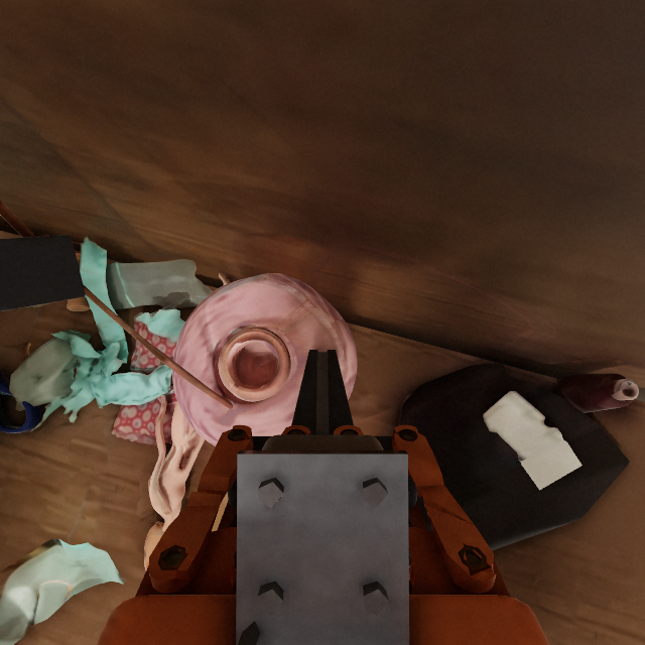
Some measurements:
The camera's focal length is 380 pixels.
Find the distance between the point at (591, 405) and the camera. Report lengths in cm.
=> 34.5 centimeters
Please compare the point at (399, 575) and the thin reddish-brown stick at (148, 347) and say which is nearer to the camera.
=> the point at (399, 575)
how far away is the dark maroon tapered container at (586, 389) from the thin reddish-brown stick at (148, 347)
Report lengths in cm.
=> 36.7 centimeters
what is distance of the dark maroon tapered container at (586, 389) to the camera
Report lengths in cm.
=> 34.4 centimeters
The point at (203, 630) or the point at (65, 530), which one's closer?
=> the point at (203, 630)
